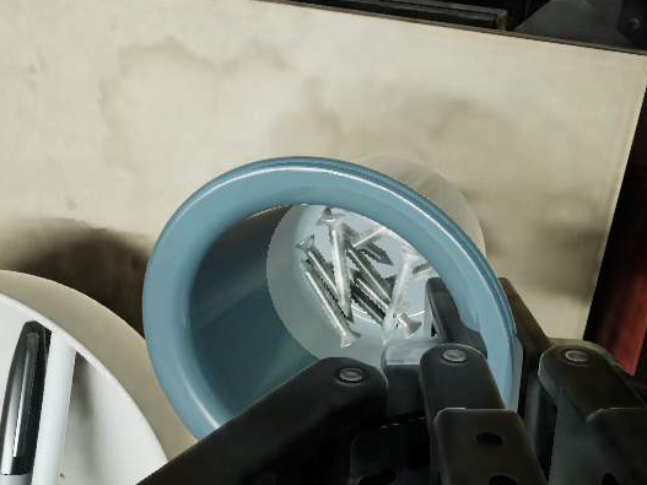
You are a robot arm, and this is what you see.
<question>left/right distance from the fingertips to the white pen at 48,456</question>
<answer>left: 126 mm</answer>
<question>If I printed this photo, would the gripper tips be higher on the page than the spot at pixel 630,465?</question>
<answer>yes</answer>
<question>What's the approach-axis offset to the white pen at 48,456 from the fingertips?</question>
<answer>approximately 56 mm</answer>
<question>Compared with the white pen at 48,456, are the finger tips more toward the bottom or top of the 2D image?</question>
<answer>top</answer>
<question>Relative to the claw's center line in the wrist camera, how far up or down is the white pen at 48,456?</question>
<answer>down: 75 mm</answer>
